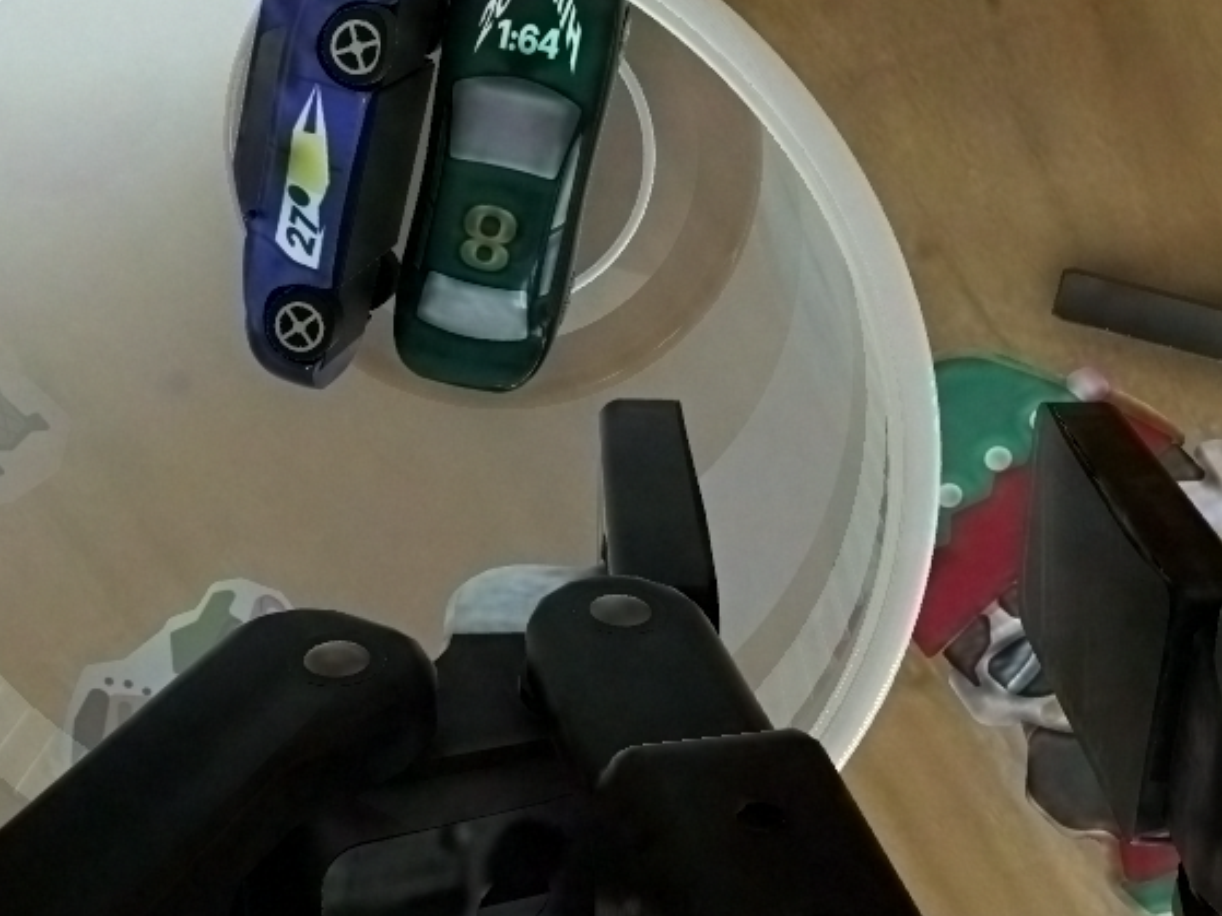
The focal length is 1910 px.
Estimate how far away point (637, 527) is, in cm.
14.0
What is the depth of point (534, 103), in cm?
28.6
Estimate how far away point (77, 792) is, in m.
0.103
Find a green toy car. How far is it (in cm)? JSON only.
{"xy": [495, 329], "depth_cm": 30.1}
